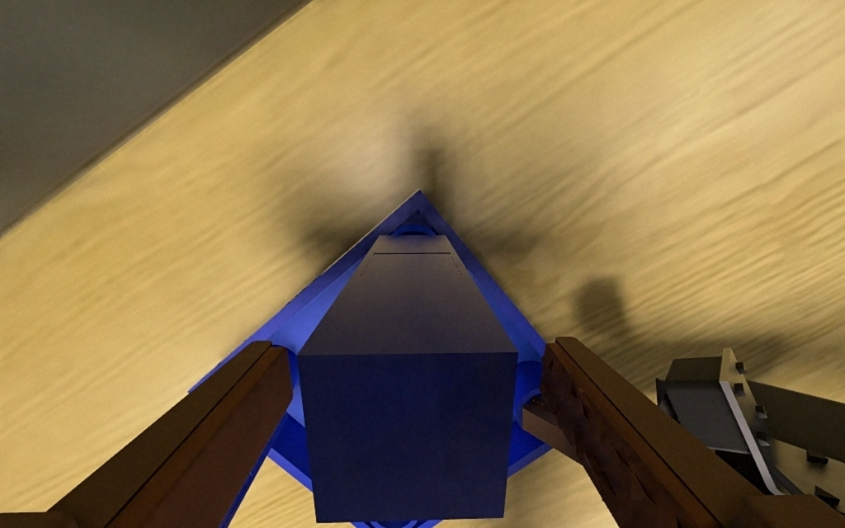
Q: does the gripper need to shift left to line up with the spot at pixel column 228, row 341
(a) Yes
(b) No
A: (a)
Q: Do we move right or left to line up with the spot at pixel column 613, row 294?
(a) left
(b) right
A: (b)
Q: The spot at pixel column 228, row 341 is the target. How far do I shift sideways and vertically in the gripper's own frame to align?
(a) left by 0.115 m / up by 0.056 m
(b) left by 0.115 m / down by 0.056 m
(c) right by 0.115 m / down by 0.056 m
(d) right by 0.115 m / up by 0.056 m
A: (b)
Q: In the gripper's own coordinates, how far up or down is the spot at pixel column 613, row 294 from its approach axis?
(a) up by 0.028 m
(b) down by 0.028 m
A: (b)
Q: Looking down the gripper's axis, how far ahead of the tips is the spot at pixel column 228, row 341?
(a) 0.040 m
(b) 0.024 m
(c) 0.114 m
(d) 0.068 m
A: (c)
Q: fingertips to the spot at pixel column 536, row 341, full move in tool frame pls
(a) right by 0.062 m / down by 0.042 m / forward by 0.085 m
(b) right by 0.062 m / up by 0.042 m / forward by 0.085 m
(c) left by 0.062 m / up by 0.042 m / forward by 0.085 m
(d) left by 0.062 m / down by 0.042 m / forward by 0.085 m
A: (a)
